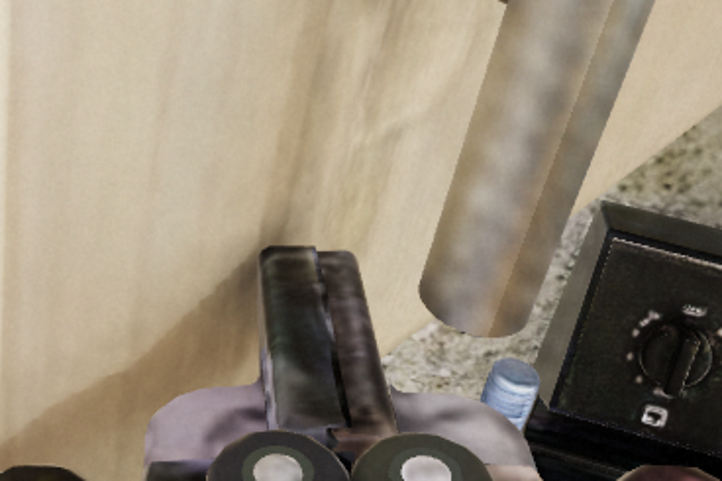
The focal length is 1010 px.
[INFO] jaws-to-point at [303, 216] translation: Left: 0.000 m, then up: 0.011 m, then forward: 0.006 m.
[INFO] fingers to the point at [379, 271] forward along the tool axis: 0.026 m.
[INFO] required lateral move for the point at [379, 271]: Right.
